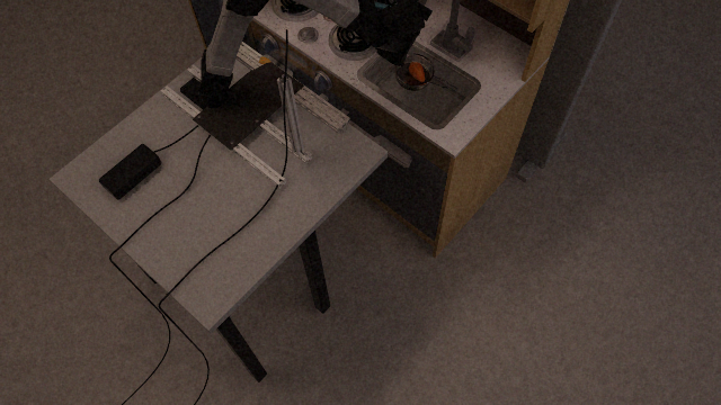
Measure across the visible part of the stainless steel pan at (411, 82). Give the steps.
Real size ≈ 7.4 cm
Edges: (412, 91), (434, 69)
Size in pixels = sqrt((434 - 412)^2 + (91 - 69)^2) = 31 px
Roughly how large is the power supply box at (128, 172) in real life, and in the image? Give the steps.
Real size ≈ 13.1 cm
Edges: (107, 191), (153, 152)
Size in pixels = sqrt((153 - 107)^2 + (191 - 152)^2) = 60 px
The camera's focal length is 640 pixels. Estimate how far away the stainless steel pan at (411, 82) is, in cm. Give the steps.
Depth = focal length * real size / size in pixels = 640 * 7.4 / 31 = 152.8 cm
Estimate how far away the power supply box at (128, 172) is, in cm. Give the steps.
Depth = focal length * real size / size in pixels = 640 * 13.1 / 60 = 139.7 cm
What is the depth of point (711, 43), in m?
2.367
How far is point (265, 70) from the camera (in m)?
1.547
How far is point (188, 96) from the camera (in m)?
1.538
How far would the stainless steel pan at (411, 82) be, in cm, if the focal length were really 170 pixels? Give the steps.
Depth = focal length * real size / size in pixels = 170 * 7.4 / 31 = 40.6 cm
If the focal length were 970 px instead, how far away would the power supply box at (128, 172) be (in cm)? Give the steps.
Depth = focal length * real size / size in pixels = 970 * 13.1 / 60 = 211.8 cm
